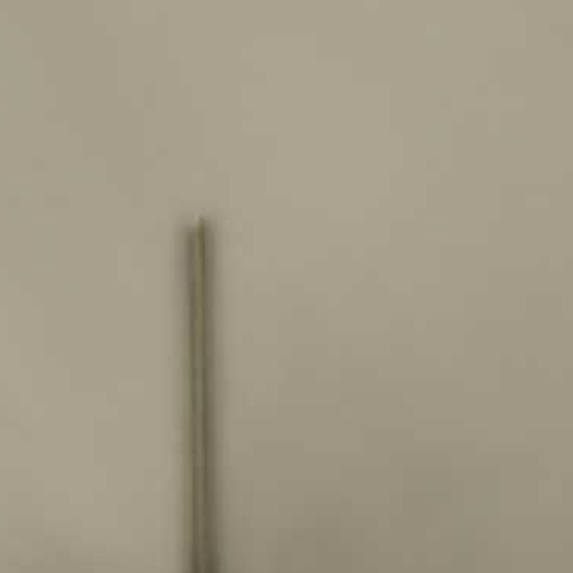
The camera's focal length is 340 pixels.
Operator: Is the thin stick at x=194, y=291 less than 20 centimetres out from the lens?
[1] Yes
[2] No
Robot: [1] Yes
Operator: Which sits closer to the camera, the point at x=562, y=399 or the point at x=53, y=199, in this frame?
[1] the point at x=53, y=199
[2] the point at x=562, y=399
Robot: [1] the point at x=53, y=199
Operator: How far apart, point to point, are the point at x=53, y=199 and the point at x=562, y=399?
[1] 18.1 centimetres
[2] 8.5 centimetres
Robot: [1] 18.1 centimetres
Operator: Not the pixel distance, the real one: how far is the point at x=68, y=290 from the thin stick at x=194, y=291?
[1] 4.2 centimetres
[2] 7.2 centimetres
Robot: [1] 4.2 centimetres
